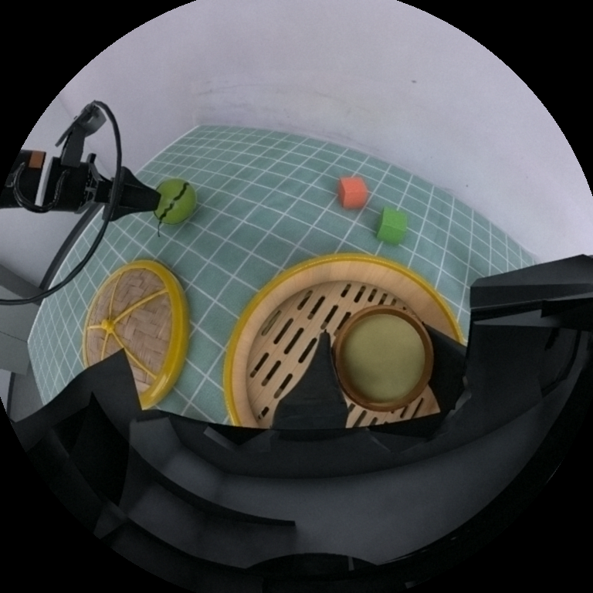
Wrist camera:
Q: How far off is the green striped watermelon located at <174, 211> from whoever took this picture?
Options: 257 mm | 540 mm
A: 257 mm
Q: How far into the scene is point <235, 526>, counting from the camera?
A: 9 mm
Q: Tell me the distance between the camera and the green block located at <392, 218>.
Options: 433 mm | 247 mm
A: 247 mm
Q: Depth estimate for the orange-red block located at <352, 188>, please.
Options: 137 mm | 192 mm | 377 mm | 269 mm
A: 269 mm
